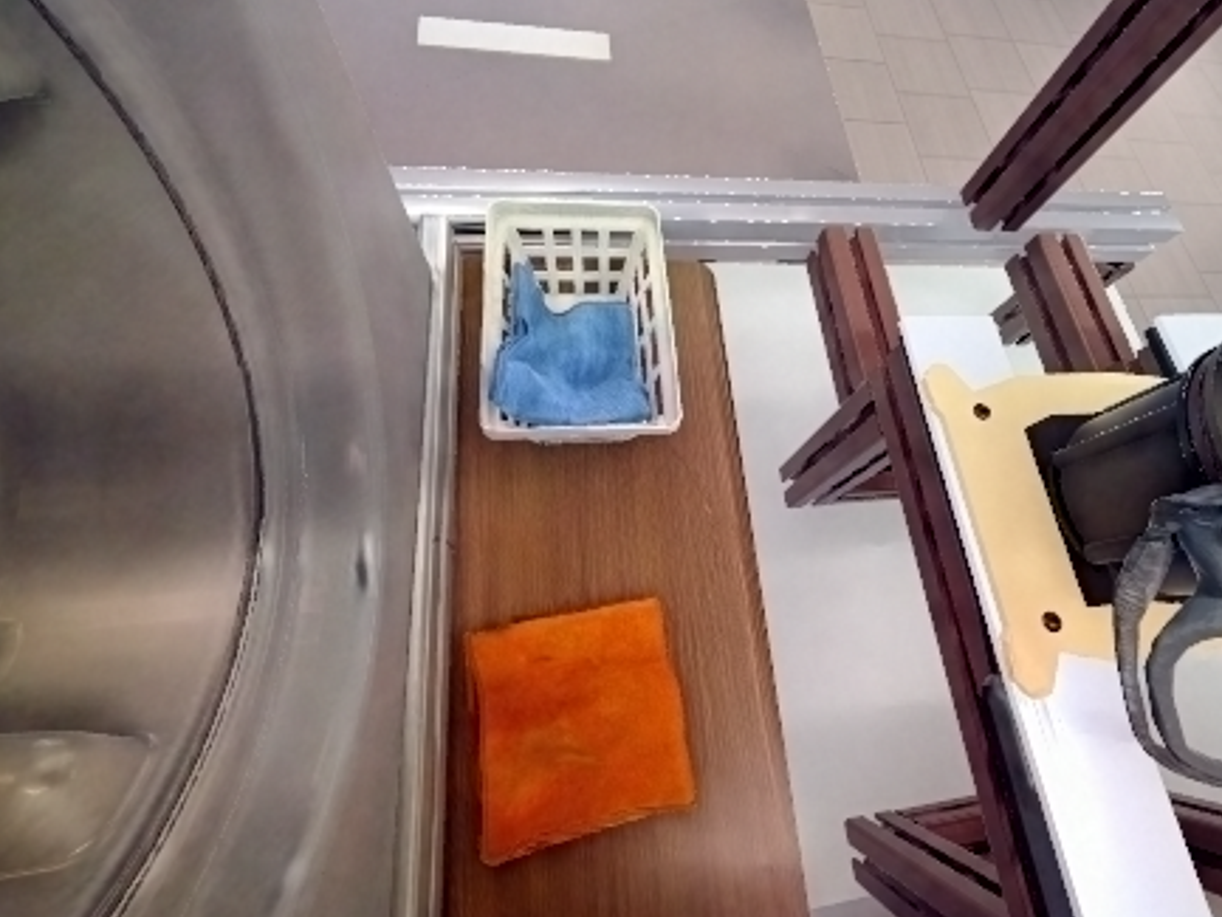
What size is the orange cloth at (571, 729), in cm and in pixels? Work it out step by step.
True size ≈ 10.4 cm
Opposite edges: (471, 751), (682, 707)
Size in pixels = √((682 − 471)² + (751 − 707)²) = 216 px
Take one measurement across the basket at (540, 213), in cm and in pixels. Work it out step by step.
True size ≈ 10.2 cm
Opposite edges: (482, 321), (671, 321)
Size in pixels = 671 − 482 = 189 px
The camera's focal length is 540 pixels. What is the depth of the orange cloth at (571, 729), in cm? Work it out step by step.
Depth = focal length × true size ÷ size in pixels = 540 × 10.4 ÷ 216 = 26.0 cm
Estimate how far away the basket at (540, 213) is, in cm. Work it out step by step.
Depth = focal length × true size ÷ size in pixels = 540 × 10.2 ÷ 189 = 29.1 cm
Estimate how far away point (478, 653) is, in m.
0.265
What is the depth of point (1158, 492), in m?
0.198
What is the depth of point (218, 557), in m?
0.185
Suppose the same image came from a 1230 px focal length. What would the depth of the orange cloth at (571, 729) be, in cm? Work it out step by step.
Depth = focal length × true size ÷ size in pixels = 1230 × 10.4 ÷ 216 = 59.2 cm
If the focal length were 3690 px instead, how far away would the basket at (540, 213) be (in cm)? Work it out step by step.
Depth = focal length × true size ÷ size in pixels = 3690 × 10.2 ÷ 189 = 199.1 cm
